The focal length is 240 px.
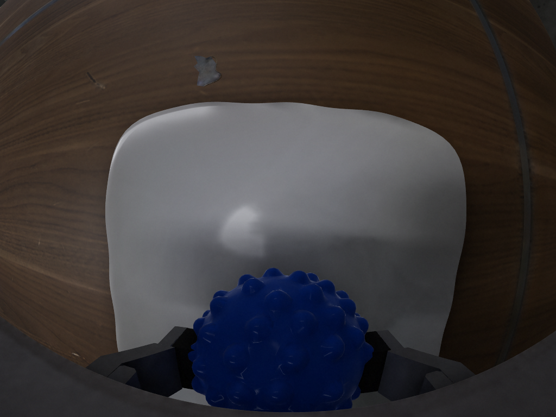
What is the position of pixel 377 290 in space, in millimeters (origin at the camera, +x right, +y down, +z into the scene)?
(58, 48, 127)

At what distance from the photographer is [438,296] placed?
0.117m

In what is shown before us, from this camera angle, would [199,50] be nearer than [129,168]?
No

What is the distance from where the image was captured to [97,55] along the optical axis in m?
0.140

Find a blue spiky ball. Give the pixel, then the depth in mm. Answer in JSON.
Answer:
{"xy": [298, 358], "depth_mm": 47}

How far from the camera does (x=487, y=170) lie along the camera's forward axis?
13.4cm

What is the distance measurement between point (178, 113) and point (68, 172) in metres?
0.117

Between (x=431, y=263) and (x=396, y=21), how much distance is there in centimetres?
18.1

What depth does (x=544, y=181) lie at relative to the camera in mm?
132

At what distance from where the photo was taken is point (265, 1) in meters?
0.138

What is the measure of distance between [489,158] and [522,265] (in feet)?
0.342

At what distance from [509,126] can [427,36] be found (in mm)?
106

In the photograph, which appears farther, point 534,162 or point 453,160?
point 534,162

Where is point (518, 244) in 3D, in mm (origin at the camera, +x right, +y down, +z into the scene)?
(206, 31, 132)

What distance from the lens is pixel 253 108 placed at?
11.6cm

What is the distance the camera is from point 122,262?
0.121 m

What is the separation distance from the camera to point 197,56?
0.452 feet
